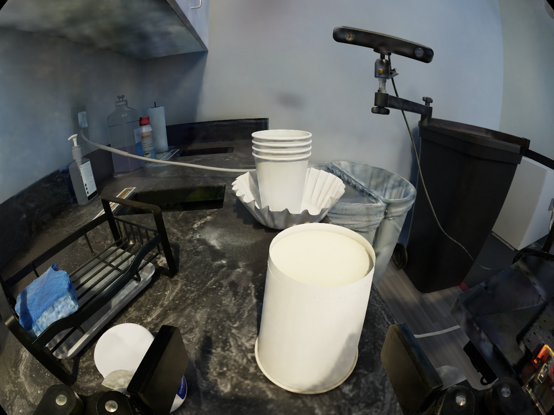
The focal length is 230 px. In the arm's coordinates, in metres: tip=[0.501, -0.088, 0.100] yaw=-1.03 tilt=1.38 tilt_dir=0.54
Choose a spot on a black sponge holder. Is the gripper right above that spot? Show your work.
Black sponge holder: pixel (134, 264)
Going straight down, the gripper lands at: (281, 393)
Error right in the image ≈ -0.138 m
Error up in the image ≈ 0.085 m
Image right, in the arm's axes = (cos(yaw), sin(yaw)) = (cos(-1.03), sin(-1.03)) = (0.515, -0.857)
Image up, in the arm's axes = (-sin(yaw), cos(yaw)) = (0.857, 0.515)
Move = error right × image right + error up × image up = -0.138 × (0.515, -0.857) + 0.085 × (0.857, 0.515) = (0.002, 0.162) m
Goal = tip + move = (0.501, -0.088) + (0.002, 0.162) = (0.503, 0.074) m
Length of the move = √(0.002² + 0.162²) = 0.162 m
Lined up (within 0.02 m)? 0.162 ≥ 0.02, so no
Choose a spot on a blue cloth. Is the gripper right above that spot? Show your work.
Blue cloth: pixel (33, 301)
Going straight down, the gripper lands at: (281, 393)
Error right in the image ≈ -0.207 m
Error up in the image ≈ -0.001 m
Image right, in the arm's axes = (cos(yaw), sin(yaw)) = (cos(-1.03), sin(-1.03)) = (0.515, -0.857)
Image up, in the arm's axes = (-sin(yaw), cos(yaw)) = (0.857, 0.515)
Move = error right × image right + error up × image up = -0.207 × (0.515, -0.857) + (-0.001) × (0.857, 0.515) = (-0.107, 0.177) m
Goal = tip + move = (0.501, -0.088) + (-0.107, 0.177) = (0.394, 0.089) m
Length of the move = √((-0.107)² + 0.177²) = 0.207 m
Lined up (within 0.02 m)? 0.207 ≥ 0.02, so no
